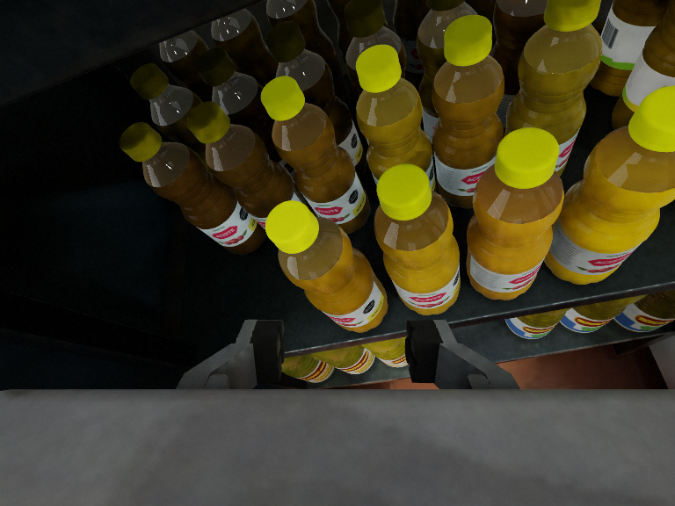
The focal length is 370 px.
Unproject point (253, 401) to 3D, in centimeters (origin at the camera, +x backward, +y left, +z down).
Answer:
(-9.3, 2.1, 3.7)

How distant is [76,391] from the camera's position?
9.7 cm

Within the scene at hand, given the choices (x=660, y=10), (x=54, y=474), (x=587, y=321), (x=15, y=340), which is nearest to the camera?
(x=54, y=474)

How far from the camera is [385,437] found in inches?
3.27

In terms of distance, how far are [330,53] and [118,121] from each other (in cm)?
28.3

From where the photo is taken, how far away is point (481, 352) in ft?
2.233

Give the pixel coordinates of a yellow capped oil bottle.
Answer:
(418, 243)

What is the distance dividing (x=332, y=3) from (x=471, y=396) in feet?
1.405

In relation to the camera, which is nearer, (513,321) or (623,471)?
(623,471)

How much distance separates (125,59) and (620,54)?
55.9cm

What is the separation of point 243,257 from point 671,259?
0.445m

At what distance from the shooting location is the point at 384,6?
20.78 inches

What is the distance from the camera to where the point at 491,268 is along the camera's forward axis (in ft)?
0.968

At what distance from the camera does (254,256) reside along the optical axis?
1.557ft

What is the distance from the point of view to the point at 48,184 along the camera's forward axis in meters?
0.368

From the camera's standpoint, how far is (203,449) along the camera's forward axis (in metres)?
0.080

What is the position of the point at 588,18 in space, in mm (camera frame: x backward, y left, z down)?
(-241, -162, -151)

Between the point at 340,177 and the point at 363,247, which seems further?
the point at 363,247
